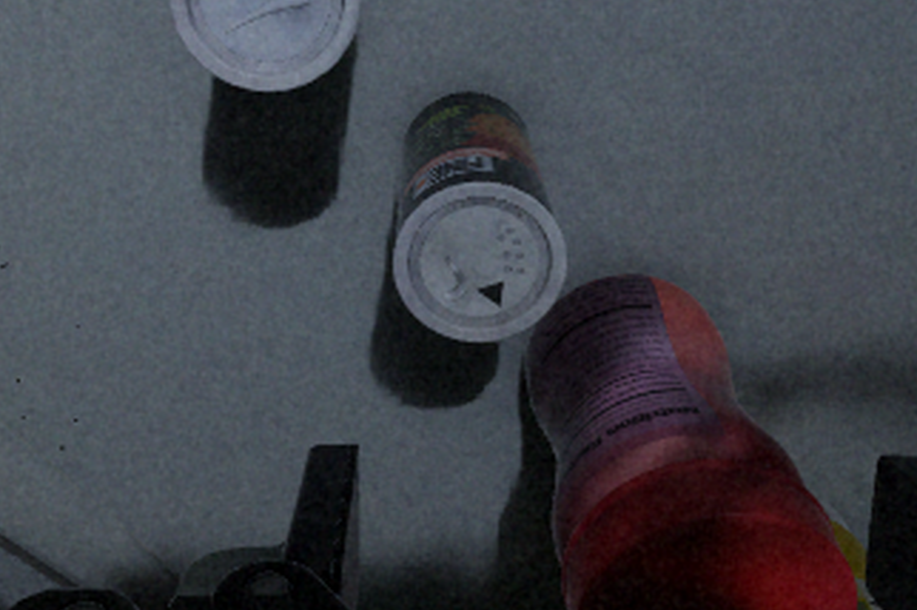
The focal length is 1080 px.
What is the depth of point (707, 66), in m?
0.330
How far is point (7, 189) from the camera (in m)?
0.350
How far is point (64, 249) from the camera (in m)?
0.359
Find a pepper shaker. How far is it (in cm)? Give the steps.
Position in the image: (499, 280)
Edge pixels: (399, 216), (554, 216)
Size in pixels = 554 − 399 = 155 px
Physical size ≈ 3.8 cm
Distance = focal length × physical size / size in pixels = 1080 × 3.8 / 155 = 26.5 cm
